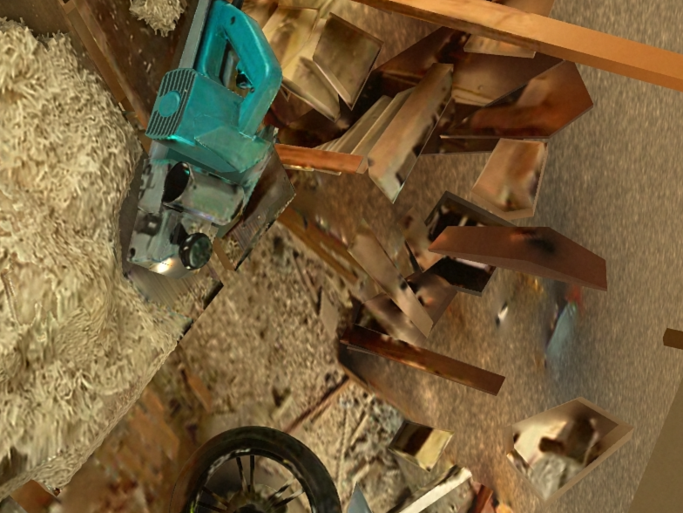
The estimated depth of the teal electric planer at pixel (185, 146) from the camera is 104.7 centimetres.
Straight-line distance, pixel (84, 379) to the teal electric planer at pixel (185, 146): 31.6 centimetres.
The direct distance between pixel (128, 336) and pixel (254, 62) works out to 38.8 centimetres.
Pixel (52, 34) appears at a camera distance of 96.6 centimetres.
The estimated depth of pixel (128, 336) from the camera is 111.5 centimetres.
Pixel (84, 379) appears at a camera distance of 106.6 centimetres.
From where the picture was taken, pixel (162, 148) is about 111.0 centimetres away.
